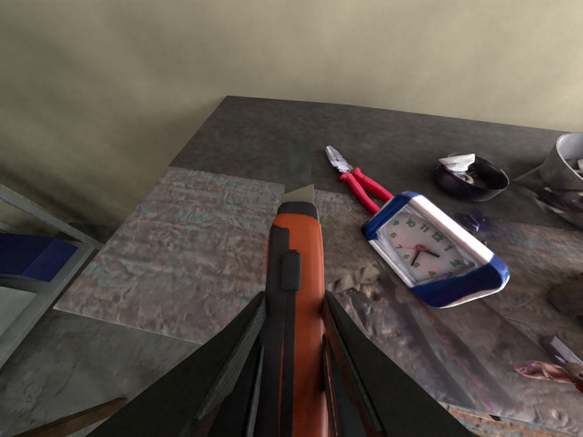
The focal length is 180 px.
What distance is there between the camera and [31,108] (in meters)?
0.567

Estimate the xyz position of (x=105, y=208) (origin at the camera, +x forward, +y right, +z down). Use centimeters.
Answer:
(103.2, -108.4, -5.7)

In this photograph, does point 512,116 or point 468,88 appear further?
point 512,116

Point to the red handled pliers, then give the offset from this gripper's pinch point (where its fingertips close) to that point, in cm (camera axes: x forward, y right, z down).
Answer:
(347,173), offset (21.7, 9.7, -12.3)

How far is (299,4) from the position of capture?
13.61 inches

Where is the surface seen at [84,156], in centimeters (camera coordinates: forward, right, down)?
(71.5, -83.6, -25.2)

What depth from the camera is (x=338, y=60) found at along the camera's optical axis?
40.8 cm

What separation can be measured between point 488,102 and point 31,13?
1084mm

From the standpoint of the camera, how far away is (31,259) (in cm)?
81.9

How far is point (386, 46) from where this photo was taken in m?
0.383

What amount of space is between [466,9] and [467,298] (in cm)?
52.3

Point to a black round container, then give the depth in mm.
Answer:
[452,174], 295 mm

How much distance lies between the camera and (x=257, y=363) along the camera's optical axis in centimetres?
7.7

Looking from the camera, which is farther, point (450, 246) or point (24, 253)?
point (24, 253)

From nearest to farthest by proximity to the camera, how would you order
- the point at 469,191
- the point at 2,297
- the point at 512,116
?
the point at 469,191 → the point at 512,116 → the point at 2,297

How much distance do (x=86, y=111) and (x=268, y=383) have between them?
90.1cm

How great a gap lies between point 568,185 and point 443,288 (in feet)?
0.989

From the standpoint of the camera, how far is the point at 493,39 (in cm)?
36.1

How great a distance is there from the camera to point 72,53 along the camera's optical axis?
441 mm
